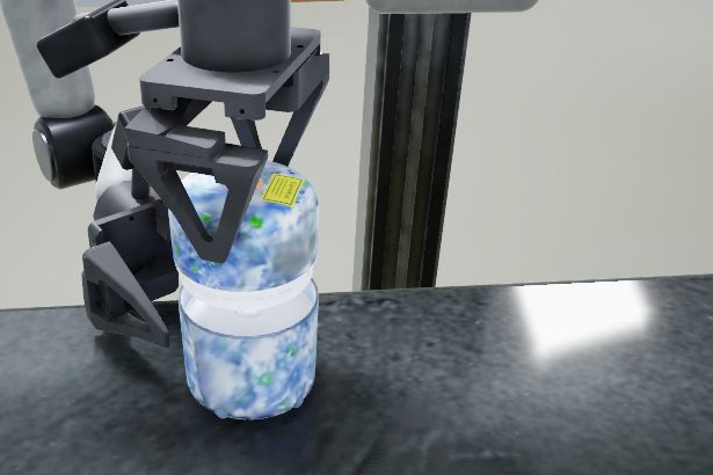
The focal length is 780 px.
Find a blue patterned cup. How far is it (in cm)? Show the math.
Pixel: (252, 368)
Edge pixels: (184, 353), (316, 347)
Apparent size = sqrt((316 - 184)^2 + (353 - 347)^2) = 132 px
Actual size: about 8.3 cm
Distance = focal length * actual size / apparent size = 780 * 8.3 / 132 = 49.0 cm
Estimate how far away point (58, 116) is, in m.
0.66
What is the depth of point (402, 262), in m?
1.02
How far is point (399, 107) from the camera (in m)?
0.92
